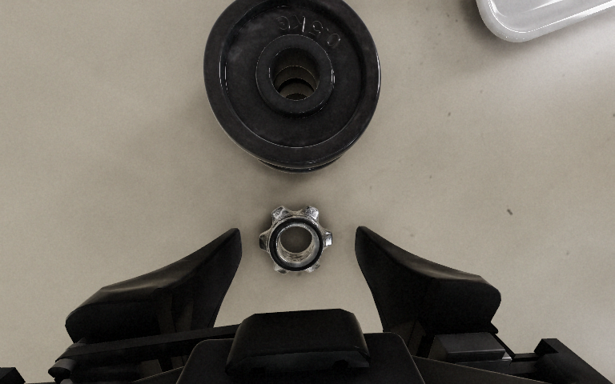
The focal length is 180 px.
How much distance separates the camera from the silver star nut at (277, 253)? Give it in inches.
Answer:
4.8 inches.
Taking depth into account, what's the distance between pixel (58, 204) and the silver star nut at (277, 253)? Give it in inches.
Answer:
6.3 inches.
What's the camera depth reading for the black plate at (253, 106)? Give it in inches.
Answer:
3.7 inches.
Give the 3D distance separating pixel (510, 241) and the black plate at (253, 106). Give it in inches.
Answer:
9.1 inches.
